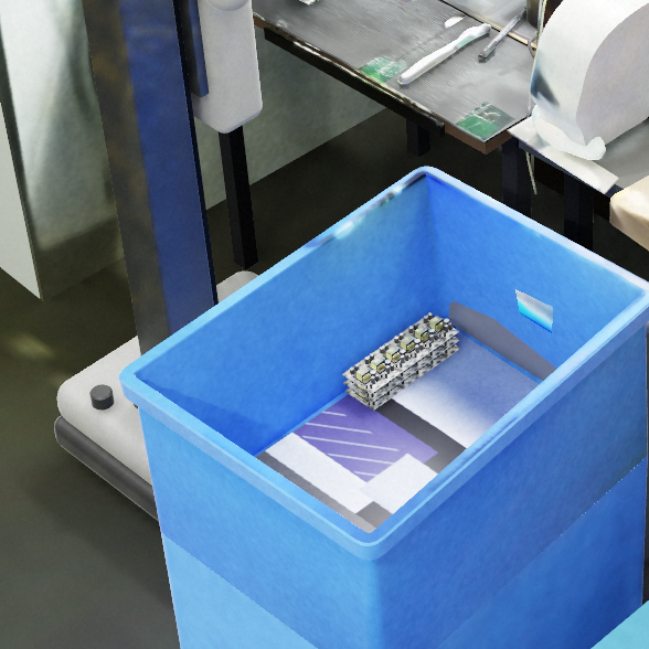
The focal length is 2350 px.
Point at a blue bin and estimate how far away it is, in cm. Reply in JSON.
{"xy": [371, 626], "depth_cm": 329.4}
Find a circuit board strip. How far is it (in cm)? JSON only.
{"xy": [410, 346], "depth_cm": 383.3}
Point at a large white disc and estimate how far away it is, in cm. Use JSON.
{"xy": [627, 80], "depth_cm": 358.2}
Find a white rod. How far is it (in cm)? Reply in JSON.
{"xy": [437, 55], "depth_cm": 384.9}
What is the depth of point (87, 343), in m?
4.542
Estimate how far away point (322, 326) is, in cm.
371.7
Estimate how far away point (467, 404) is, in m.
3.807
